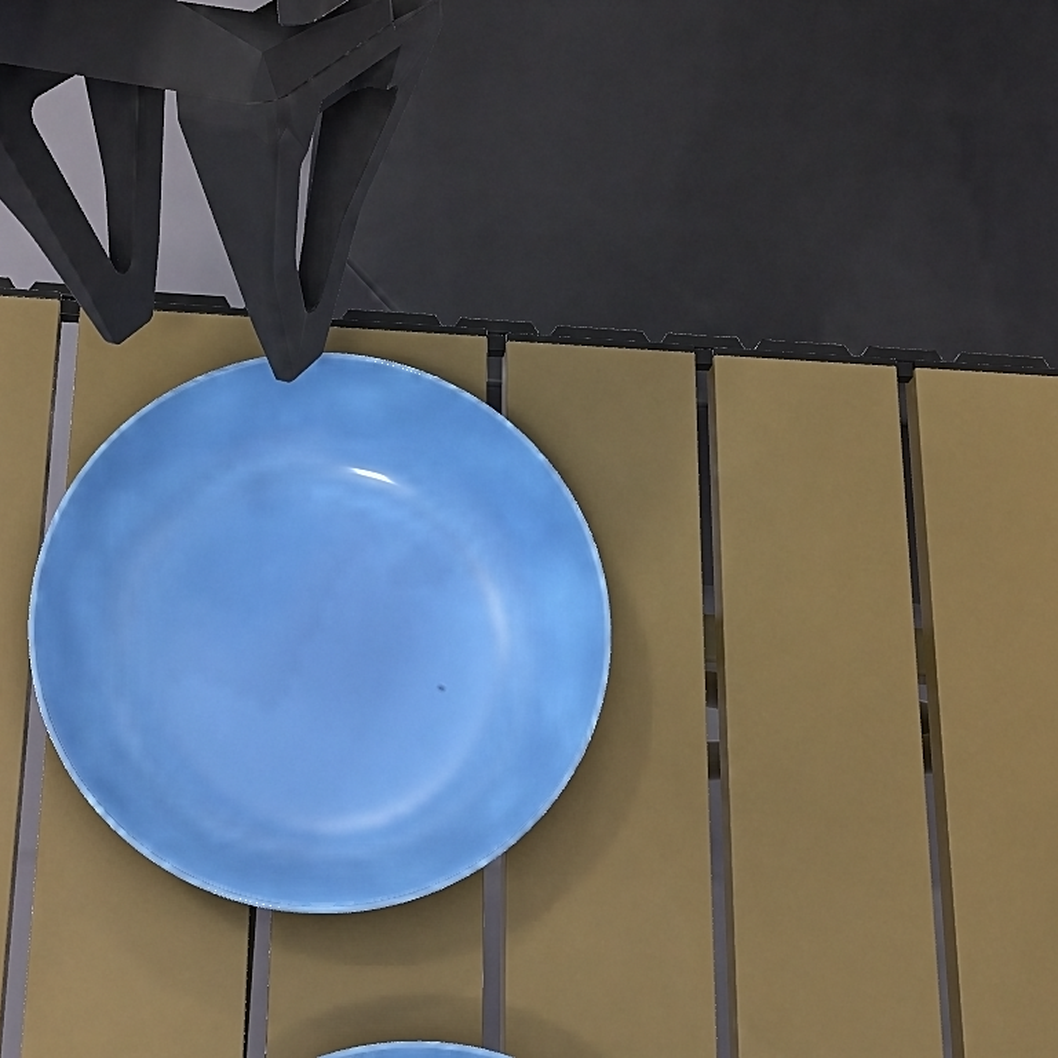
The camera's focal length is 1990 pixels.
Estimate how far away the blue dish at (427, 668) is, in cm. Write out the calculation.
Real span ≈ 13.4 cm
Opposite edges: (29, 633), (611, 633)
Span in pixels = 611 - 29 = 582 px
Distance from the camera = focal length × real span / span in pixels = 1990 × 13.4 / 582 = 45.8 cm
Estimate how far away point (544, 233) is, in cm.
76.2
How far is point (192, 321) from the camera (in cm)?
51.2
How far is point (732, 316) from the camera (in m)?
0.760
